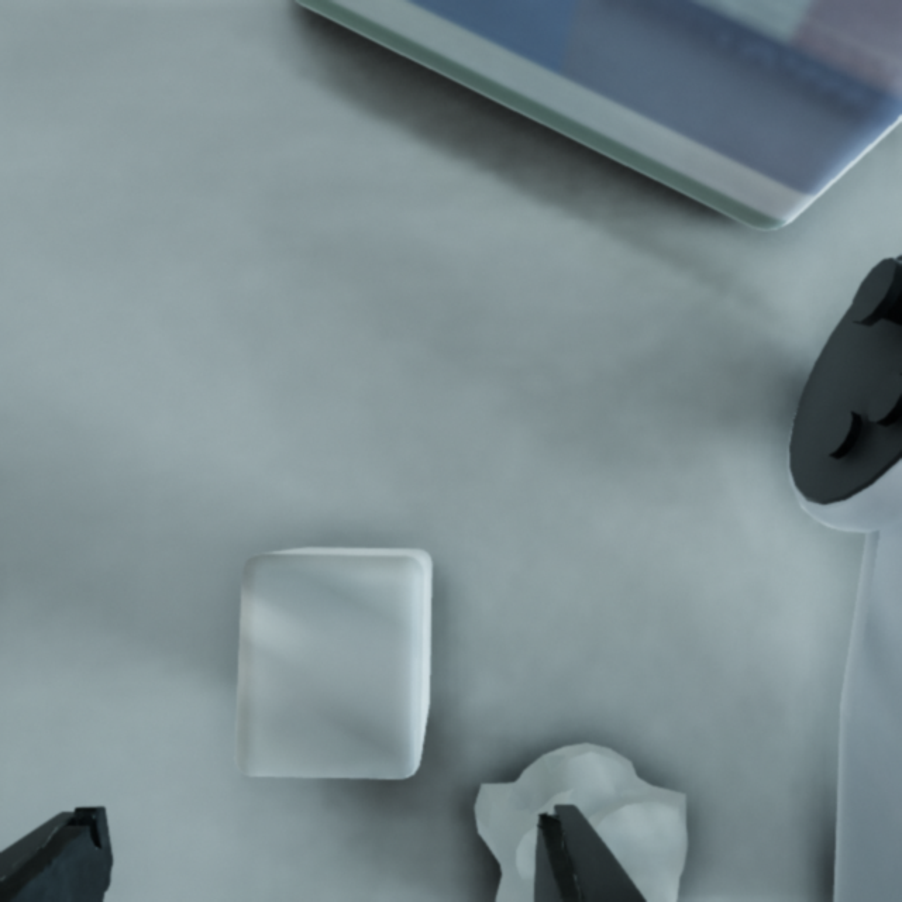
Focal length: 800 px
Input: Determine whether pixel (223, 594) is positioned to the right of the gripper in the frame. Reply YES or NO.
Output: NO.
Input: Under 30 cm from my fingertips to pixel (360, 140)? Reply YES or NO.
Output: YES.
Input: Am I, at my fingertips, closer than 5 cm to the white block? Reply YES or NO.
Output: YES.
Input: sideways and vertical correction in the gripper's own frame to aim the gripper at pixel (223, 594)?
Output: 3.3 cm to the left and 1.1 cm down.
